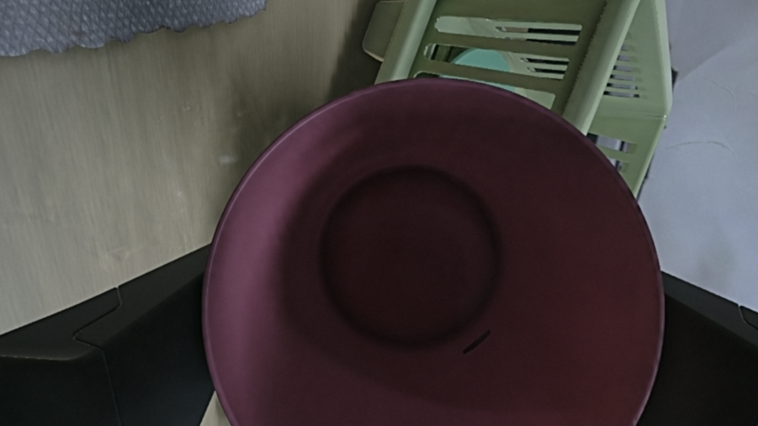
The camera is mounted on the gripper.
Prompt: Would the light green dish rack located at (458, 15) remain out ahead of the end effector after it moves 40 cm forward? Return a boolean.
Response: False

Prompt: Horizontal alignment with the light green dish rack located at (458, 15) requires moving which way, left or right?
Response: Right

